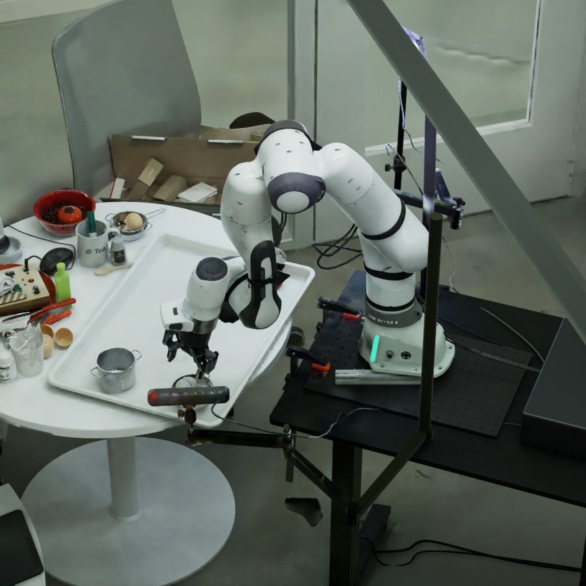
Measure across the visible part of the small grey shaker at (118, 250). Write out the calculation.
Actual size ≈ 7.7 cm
Edge pixels: (118, 236), (118, 266)
Size in pixels = 266 - 236 = 30 px
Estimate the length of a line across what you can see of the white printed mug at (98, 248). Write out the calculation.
Actual size ≈ 12.1 cm
Edge pixels: (98, 220), (98, 267)
Size in pixels = 267 - 220 = 47 px
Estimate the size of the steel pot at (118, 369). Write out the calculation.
Actual size ≈ 11.4 cm
Edge pixels: (109, 392), (120, 346)
Size in pixels = √((120 - 109)² + (392 - 346)²) = 47 px
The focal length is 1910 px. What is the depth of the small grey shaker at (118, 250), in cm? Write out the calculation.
Distance = focal length × actual size / size in pixels = 1910 × 7.7 / 30 = 490.2 cm
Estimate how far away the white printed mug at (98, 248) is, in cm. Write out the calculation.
Distance = focal length × actual size / size in pixels = 1910 × 12.1 / 47 = 491.7 cm
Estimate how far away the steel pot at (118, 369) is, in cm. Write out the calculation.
Distance = focal length × actual size / size in pixels = 1910 × 11.4 / 47 = 463.3 cm
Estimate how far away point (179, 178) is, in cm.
548.0
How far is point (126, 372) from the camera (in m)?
4.529
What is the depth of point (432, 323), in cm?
403.6
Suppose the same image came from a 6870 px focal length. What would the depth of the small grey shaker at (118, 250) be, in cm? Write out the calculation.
Distance = focal length × actual size / size in pixels = 6870 × 7.7 / 30 = 1763.3 cm
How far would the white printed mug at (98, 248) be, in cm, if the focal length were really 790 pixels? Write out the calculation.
Distance = focal length × actual size / size in pixels = 790 × 12.1 / 47 = 203.4 cm
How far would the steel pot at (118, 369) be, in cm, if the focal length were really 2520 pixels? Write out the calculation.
Distance = focal length × actual size / size in pixels = 2520 × 11.4 / 47 = 611.2 cm
